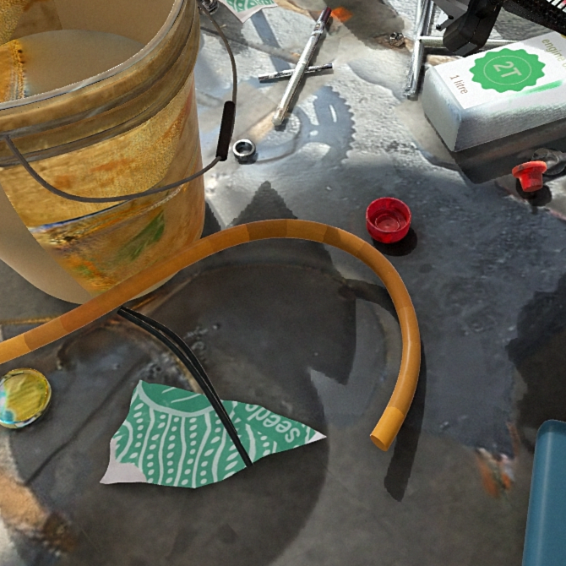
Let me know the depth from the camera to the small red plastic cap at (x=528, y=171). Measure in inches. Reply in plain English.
About 27.9 inches.
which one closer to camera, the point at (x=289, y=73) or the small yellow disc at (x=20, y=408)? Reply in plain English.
I'd say the small yellow disc at (x=20, y=408).
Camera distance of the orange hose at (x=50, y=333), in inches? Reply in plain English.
About 24.4 inches.
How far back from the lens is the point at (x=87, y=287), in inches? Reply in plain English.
Approximately 24.9 inches.
